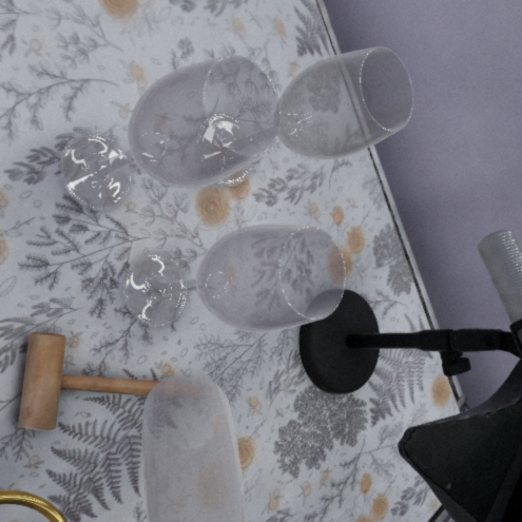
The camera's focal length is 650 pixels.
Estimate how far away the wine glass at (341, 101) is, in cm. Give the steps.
Physical size ≈ 7.4 cm
Edges: (327, 58), (359, 151)
Size in pixels = √((359 − 327)² + (151 − 58)²) = 98 px
Depth = focal length × physical size ÷ size in pixels = 650 × 7.4 ÷ 98 = 49.1 cm
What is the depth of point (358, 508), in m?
0.731
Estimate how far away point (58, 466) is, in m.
0.524
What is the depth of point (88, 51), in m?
0.555
